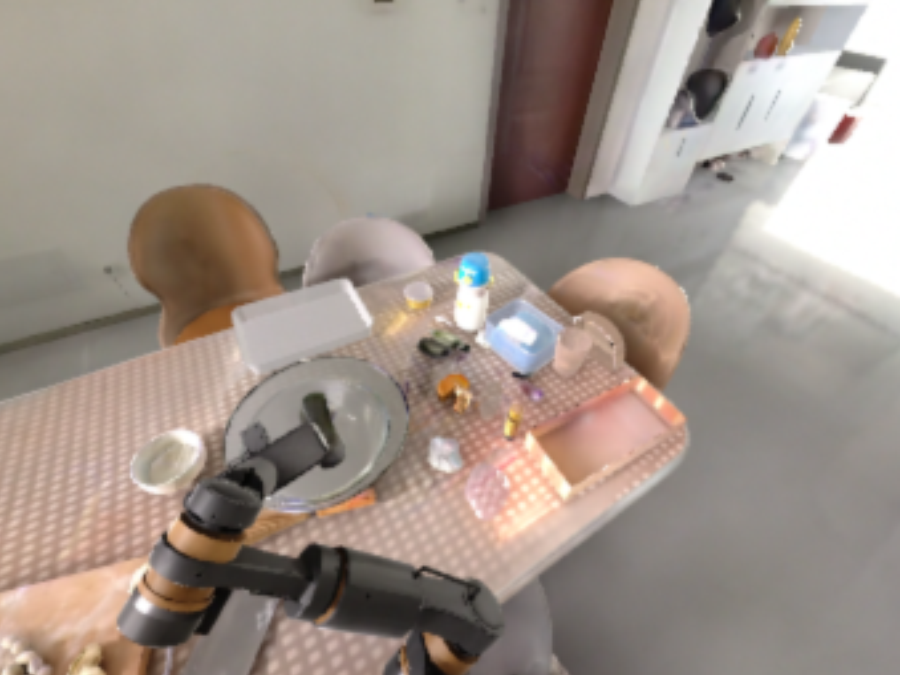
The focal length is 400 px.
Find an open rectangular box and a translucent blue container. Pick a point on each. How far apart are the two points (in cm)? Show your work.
Open rectangular box: at (614, 421), depth ~ 84.7 cm
Translucent blue container: at (524, 333), depth ~ 91.0 cm
Offset in the image plane ~ 25.6 cm
Depth offset = 91.0 - 84.7 = 6.3 cm
Total distance = sqrt(offset in the image plane**2 + depth offset**2) = sqrt(25.6**2 + 6.3**2) = 26.4 cm
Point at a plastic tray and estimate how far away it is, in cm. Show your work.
Location: (311, 328)
Edge pixels: (239, 344), (363, 302)
Size in pixels = sqrt((363 - 239)**2 + (344 - 302)**2) = 131 px
Physical size ~ 30.6 cm
Depth = focal length * physical size / size in pixels = 400 * 30.6 / 131 = 93.4 cm
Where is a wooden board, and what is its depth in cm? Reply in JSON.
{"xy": [65, 604], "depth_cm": 56.7}
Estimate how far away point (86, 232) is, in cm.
172.0
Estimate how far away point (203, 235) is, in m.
1.398
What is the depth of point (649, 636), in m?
1.175
